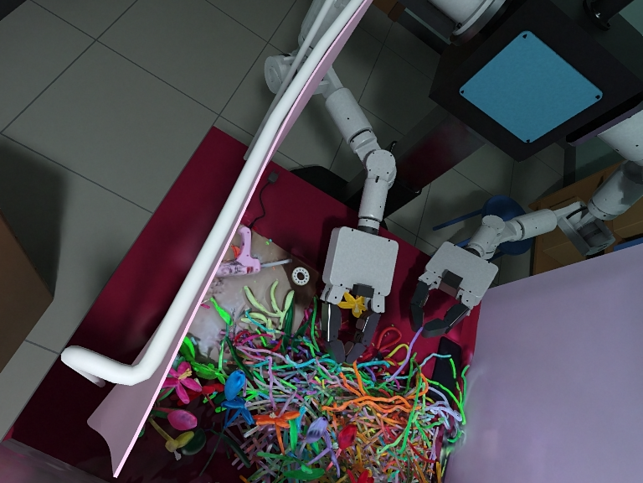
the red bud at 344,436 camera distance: 2.6ft
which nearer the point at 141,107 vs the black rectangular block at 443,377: the black rectangular block at 443,377
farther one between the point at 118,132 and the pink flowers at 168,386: the point at 118,132
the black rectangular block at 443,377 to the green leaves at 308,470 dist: 1.7ft
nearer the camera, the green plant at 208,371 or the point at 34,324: the green plant at 208,371
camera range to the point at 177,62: 6.3ft
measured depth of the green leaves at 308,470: 2.3ft
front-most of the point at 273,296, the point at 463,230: the point at 273,296
